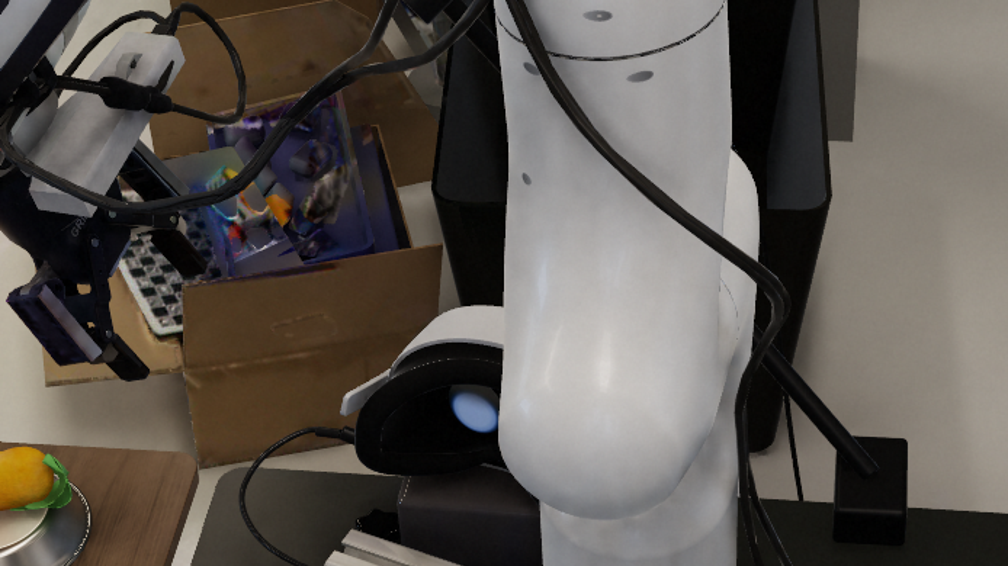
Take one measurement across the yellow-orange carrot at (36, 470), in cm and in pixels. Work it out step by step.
Physical size: about 4.3 cm
Edge pixels: (36, 448), (36, 509)
Apparent size = 509 - 448 = 61 px
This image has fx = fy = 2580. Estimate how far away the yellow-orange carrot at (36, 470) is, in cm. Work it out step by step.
Distance from the camera = focal length * physical size / apparent size = 2580 * 4.3 / 61 = 181.9 cm
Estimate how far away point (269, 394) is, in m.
2.87
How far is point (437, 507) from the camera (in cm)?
174.3
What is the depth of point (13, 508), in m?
1.80
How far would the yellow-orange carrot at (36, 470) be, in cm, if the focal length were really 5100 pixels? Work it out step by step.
Distance from the camera = focal length * physical size / apparent size = 5100 * 4.3 / 61 = 359.5 cm
